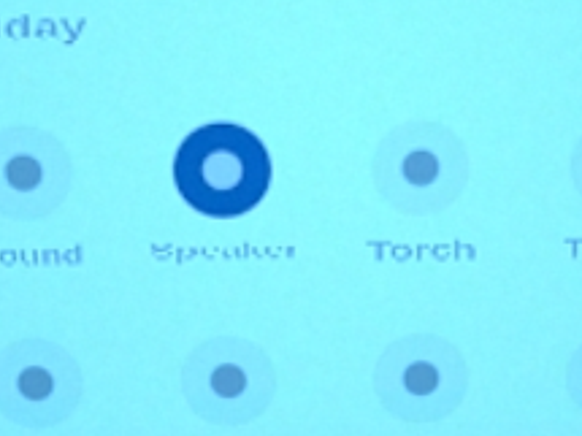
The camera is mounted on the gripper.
Query: How far does the camera sit from the spot at (577,134)? [mm]
Result: approx. 103 millimetres
Query: How far is the spot at (577,134) away from the spot at (426,282)? [mm]
Result: approx. 17 millimetres
Query: how far the spot at (250,245) from the spot at (326,33)
[mm]
Result: approx. 18 millimetres
Query: how far away is the spot at (250,245) from the camera in this shot
[mm]
Result: approx. 106 millimetres
Query: Does the spot at (326,33) lie beyond 200 millimetres of the camera?
Result: nope
Query: For this image, determine the depth of the spot at (93,14). [mm]
Result: approx. 102 millimetres
